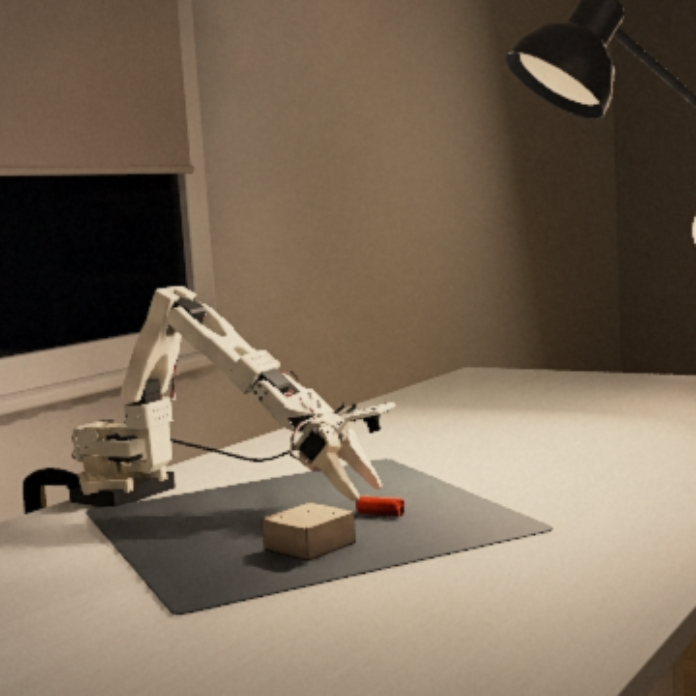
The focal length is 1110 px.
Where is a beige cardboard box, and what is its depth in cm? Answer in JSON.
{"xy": [329, 528], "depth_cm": 108.5}
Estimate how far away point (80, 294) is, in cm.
194.8
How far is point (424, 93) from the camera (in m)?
2.97
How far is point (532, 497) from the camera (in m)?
1.26
